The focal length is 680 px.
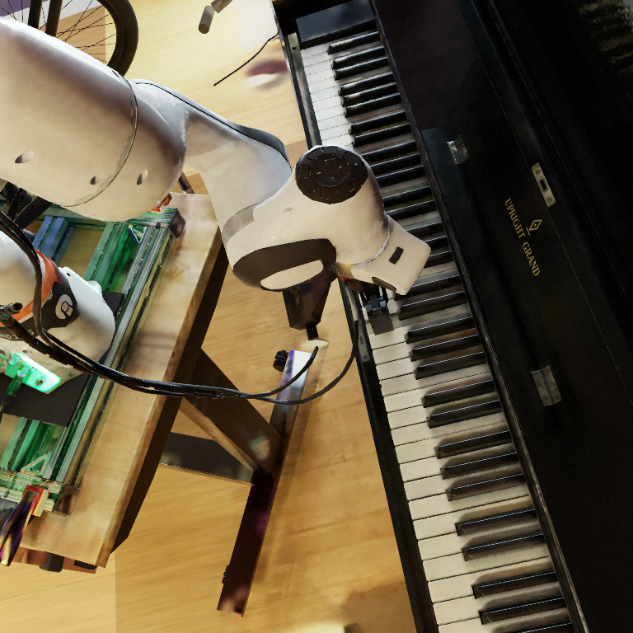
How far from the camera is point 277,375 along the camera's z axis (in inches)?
71.43

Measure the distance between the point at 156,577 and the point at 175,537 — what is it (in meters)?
0.099

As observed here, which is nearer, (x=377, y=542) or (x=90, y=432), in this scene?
(x=90, y=432)

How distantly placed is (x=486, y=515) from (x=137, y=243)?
670 millimetres

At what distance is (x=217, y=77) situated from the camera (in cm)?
242.8

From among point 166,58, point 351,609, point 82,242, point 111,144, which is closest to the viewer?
point 111,144

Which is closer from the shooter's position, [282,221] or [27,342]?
[282,221]

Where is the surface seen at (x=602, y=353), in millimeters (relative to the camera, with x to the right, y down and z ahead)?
(293, 38, 697)

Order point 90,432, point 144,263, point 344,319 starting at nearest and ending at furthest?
point 90,432 → point 144,263 → point 344,319

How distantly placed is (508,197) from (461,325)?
184 mm

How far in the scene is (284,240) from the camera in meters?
0.685

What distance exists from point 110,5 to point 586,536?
6.956ft

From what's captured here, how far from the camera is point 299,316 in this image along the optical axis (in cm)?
80.6

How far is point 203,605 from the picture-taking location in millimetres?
1583

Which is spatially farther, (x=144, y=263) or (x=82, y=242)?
(x=82, y=242)

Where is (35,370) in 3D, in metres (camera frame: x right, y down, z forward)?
(-0.416, 0.080, 1.003)

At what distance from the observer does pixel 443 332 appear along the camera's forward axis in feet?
3.035

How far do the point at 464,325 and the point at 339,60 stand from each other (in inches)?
22.59

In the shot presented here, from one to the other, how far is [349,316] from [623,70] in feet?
1.650

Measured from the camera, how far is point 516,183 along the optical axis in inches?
32.67

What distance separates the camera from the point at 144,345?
104.3cm

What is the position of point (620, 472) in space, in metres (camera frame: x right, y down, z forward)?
(0.296, 0.152, 0.661)

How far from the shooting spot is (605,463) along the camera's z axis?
0.675 m
